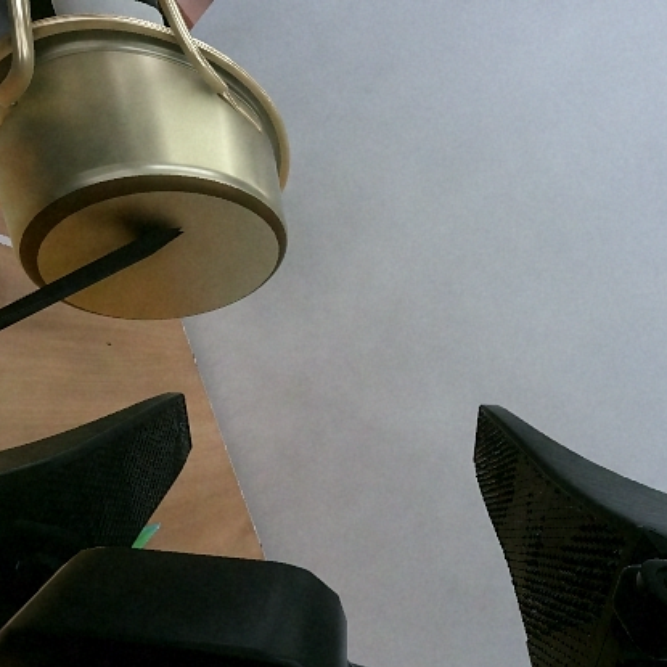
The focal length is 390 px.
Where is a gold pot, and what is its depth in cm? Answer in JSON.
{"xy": [71, 171], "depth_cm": 15.1}
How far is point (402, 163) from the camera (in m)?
0.41
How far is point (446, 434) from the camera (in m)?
0.36
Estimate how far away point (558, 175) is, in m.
0.34
